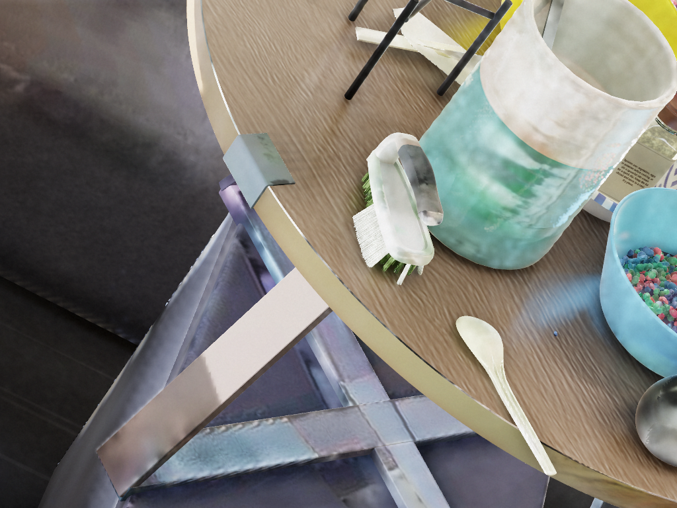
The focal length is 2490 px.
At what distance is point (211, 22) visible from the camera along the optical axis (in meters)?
1.932

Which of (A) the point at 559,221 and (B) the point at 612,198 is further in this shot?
(B) the point at 612,198

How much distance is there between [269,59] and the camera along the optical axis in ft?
6.355

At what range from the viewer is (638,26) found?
6.124ft

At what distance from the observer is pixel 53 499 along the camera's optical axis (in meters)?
2.726

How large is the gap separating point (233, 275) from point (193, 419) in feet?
1.023

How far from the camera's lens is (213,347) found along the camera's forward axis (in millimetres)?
2111

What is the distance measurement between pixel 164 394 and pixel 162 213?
837 millimetres

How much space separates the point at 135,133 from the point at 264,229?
0.486 metres

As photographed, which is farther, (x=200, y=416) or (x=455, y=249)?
(x=200, y=416)

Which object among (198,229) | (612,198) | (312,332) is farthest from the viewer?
(198,229)

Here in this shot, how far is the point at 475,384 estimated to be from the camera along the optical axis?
1806 mm

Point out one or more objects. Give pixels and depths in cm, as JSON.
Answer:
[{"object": "black stand", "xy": [480, 41], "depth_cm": 196.8}, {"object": "handled utensil", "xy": [381, 222], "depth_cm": 183.2}, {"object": "cream utensil", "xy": [478, 329], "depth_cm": 182.8}]

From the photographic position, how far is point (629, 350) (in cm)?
190.2

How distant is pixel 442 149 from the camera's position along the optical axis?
1.866 metres

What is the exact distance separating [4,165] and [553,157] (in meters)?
1.266

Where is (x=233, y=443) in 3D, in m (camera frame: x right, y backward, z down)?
(-0.094, -2.242, 0.171)

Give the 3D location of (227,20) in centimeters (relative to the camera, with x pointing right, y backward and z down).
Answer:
(-8.7, -194.4, -18.3)
